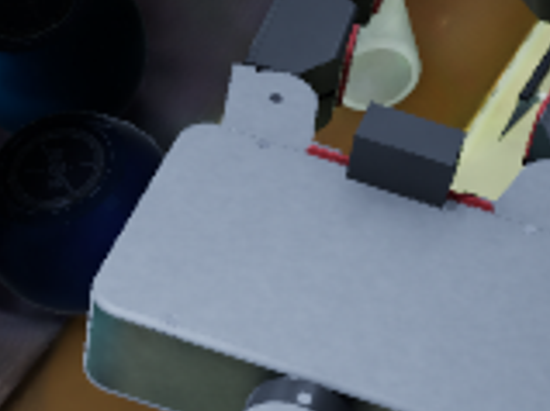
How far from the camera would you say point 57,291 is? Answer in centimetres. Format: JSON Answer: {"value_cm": 129}
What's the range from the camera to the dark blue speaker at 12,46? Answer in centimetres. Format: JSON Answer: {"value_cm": 136}
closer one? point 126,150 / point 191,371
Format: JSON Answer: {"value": "point 191,371"}
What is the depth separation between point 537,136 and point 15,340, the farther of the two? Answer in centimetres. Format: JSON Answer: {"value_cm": 48}
